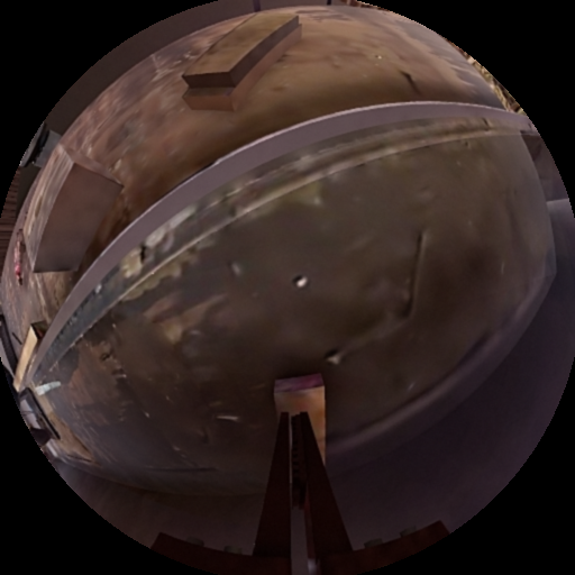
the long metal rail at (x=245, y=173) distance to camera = 138 mm
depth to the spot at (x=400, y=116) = 119 mm
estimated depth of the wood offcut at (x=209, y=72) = 88 mm
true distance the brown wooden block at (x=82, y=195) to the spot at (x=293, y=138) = 186 mm
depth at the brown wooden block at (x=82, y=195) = 99 mm
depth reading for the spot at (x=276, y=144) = 118 mm
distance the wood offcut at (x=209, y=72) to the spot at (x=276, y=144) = 97 mm
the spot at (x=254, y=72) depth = 111 mm
